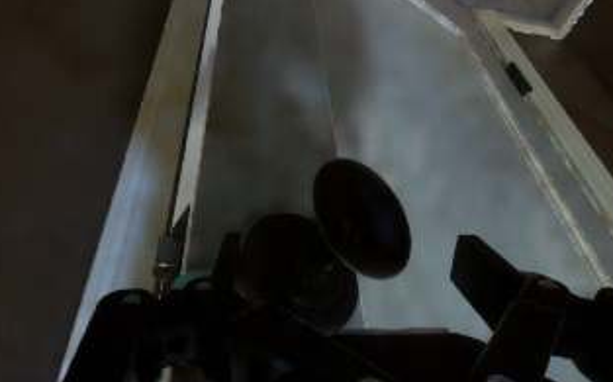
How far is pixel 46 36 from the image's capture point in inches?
23.05

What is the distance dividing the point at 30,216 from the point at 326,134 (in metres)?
0.309

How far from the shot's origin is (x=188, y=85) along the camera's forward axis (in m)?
0.579

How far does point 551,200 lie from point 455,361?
549 millimetres

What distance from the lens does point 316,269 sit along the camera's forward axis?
0.602 ft

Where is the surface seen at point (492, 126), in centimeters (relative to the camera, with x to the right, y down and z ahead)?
(27.7, -9.0, 60.8)

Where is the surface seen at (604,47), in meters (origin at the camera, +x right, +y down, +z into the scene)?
(0.659, -0.307, 0.926)

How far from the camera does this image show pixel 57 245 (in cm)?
37.3

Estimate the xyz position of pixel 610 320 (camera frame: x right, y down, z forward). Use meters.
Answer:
(0.086, 0.037, 0.110)

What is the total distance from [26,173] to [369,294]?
39.2 cm

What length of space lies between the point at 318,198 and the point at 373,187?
0.023 m

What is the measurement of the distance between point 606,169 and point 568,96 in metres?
0.234

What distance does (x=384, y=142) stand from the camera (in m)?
0.376

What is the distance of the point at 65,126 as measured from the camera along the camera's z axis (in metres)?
0.478

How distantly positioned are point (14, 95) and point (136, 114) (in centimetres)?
14.2

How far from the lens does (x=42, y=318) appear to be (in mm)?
325

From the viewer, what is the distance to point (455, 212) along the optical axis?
1.216 ft

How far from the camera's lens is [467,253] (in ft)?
0.496
